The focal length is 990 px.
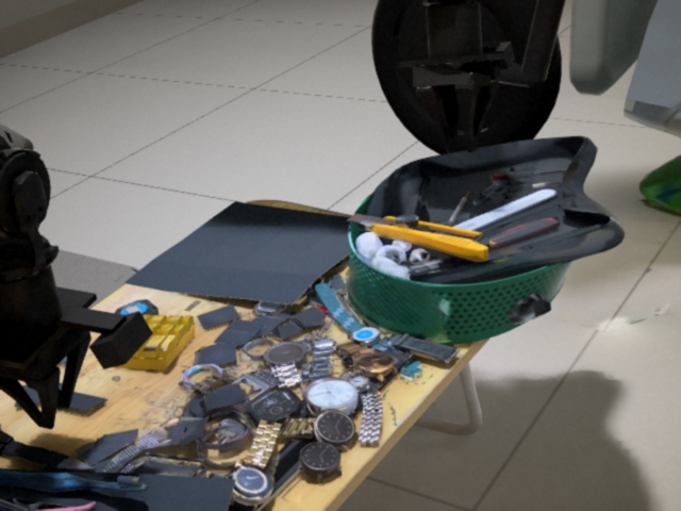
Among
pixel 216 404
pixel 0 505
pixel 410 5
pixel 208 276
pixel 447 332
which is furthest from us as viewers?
pixel 410 5

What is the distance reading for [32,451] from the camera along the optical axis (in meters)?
0.870

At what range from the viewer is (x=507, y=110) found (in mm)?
1906

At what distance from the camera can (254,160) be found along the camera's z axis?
7.245ft

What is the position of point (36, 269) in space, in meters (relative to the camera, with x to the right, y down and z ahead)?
(-0.231, 0.011, 0.752)

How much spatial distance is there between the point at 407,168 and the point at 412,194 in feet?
0.120

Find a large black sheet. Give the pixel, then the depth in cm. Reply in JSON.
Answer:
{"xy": [236, 263], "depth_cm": 114.8}

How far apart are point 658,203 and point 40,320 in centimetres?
125.8

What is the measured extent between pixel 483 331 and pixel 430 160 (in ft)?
0.887

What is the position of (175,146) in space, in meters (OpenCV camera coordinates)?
(-0.392, -0.258, 2.344)

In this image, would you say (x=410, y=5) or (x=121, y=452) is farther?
(x=410, y=5)

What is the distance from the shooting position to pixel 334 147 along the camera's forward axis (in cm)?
222.5

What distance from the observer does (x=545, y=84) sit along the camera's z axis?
1837 mm

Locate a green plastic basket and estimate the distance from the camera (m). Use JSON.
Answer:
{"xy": [405, 297], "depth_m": 0.962}

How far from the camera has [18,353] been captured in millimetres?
767

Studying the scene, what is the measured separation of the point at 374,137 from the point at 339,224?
105.4 centimetres

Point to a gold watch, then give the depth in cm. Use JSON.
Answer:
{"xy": [259, 483], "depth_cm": 78.2}

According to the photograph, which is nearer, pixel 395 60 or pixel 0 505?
pixel 0 505

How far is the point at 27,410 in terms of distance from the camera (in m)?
0.835

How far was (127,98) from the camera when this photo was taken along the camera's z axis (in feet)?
8.937
